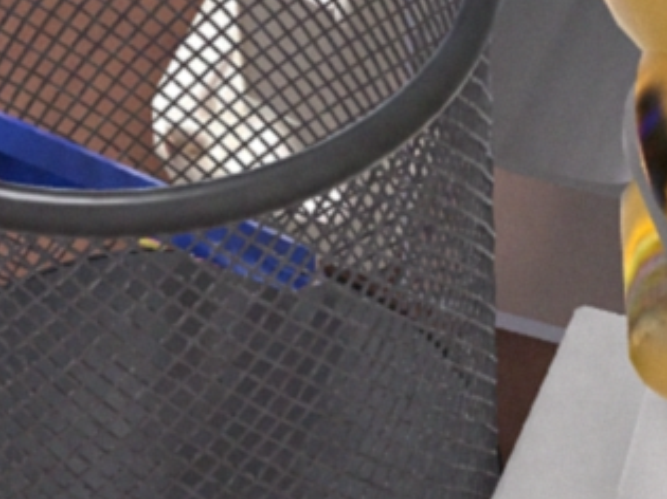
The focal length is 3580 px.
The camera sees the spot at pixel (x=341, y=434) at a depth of 482 millimeters.
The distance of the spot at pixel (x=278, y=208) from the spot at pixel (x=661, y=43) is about 49 millimeters.
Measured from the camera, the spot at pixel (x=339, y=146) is 388 millimeters away.
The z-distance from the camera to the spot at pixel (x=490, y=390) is 454 millimeters.
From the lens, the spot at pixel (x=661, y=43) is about 364 millimeters away.
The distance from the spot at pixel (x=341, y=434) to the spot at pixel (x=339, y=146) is 101 millimeters.
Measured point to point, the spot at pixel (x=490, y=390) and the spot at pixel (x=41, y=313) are 75 millimeters apart.
